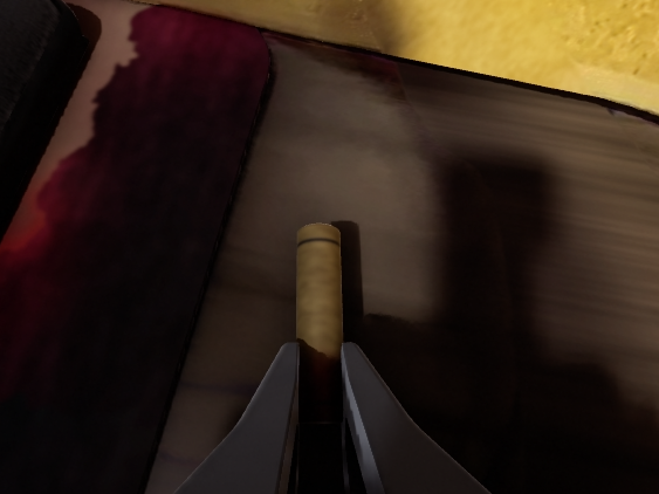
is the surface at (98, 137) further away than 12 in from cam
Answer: no
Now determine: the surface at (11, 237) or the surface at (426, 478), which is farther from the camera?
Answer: the surface at (11, 237)
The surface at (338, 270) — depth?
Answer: 4.6 in
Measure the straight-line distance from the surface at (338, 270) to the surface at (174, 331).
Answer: 1.9 in
